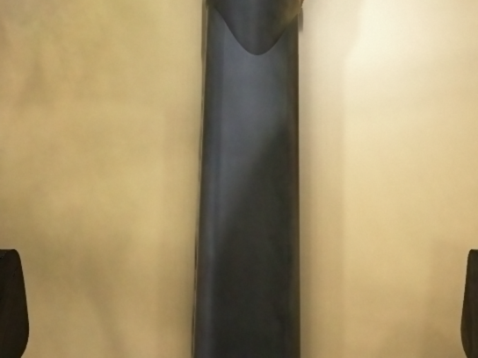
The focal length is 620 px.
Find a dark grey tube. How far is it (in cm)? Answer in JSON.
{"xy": [244, 132], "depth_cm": 20.2}
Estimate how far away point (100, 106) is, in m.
0.230
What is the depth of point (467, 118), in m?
0.230
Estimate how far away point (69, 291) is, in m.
0.211
